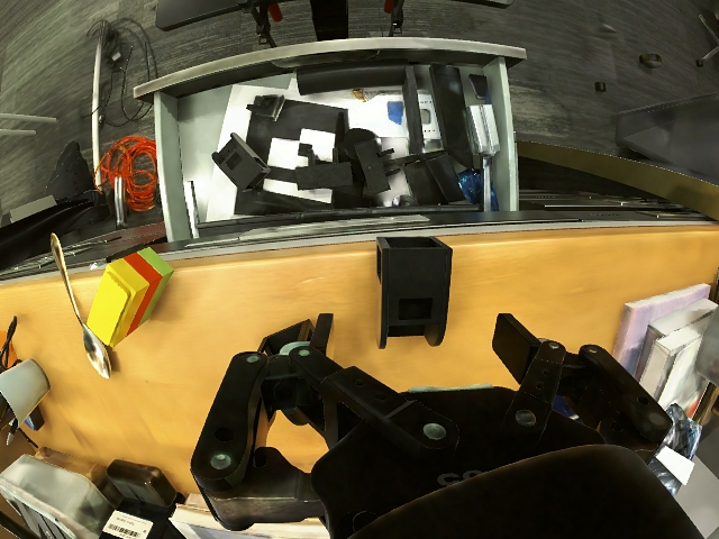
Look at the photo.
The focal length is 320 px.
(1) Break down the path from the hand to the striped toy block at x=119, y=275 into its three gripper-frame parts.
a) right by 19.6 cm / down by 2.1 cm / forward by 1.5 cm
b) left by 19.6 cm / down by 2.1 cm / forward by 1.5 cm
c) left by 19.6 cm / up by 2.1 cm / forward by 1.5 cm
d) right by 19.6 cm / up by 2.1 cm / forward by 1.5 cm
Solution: c)
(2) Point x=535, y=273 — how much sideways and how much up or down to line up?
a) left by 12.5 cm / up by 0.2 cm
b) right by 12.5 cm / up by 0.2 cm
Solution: b)
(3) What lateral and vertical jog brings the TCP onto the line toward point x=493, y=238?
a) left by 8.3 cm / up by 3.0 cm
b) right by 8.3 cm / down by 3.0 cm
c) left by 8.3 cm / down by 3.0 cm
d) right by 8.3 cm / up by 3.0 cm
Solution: d)
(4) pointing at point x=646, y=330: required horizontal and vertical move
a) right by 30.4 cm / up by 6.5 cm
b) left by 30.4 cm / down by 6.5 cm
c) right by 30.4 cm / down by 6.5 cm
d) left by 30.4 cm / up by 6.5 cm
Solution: c)
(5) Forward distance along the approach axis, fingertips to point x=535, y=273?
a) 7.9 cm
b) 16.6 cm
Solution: a)
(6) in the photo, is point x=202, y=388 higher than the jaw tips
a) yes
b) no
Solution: b)
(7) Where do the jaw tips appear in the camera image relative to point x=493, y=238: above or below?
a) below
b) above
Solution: a)
